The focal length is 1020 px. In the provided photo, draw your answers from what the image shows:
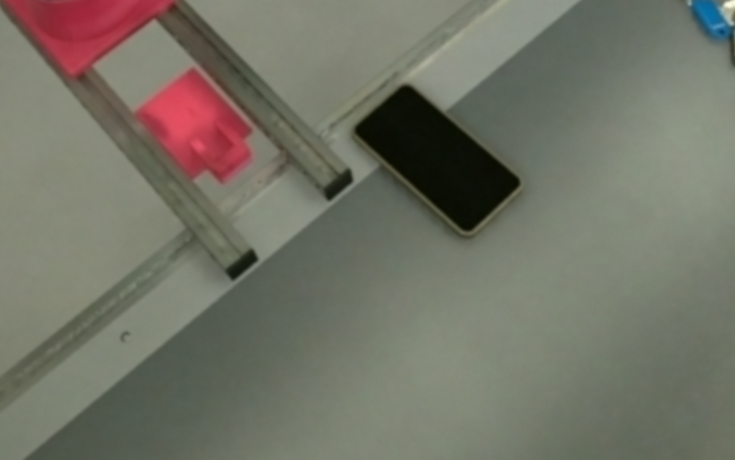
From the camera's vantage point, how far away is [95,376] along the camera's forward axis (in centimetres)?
87.0

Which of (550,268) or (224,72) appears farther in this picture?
(224,72)

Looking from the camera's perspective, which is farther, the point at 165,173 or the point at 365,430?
the point at 165,173

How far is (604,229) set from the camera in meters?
0.890

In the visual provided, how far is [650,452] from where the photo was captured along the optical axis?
32.38 inches

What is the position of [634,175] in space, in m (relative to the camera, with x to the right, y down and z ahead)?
(0.234, -0.049, 0.906)

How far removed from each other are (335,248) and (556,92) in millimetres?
251

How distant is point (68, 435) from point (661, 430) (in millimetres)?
478

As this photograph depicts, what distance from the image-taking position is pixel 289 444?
0.840 meters

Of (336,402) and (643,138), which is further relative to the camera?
(643,138)

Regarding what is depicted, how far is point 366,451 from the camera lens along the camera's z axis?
2.740 ft

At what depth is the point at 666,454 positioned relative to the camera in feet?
2.695

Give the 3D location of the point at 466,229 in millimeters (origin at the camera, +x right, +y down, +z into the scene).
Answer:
(85, -2, 886)

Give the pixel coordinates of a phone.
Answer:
(393, 141)

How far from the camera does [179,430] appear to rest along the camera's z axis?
85.0cm

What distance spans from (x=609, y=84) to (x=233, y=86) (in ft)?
1.137

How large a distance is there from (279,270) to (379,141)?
5.78 inches

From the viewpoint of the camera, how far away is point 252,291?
889mm
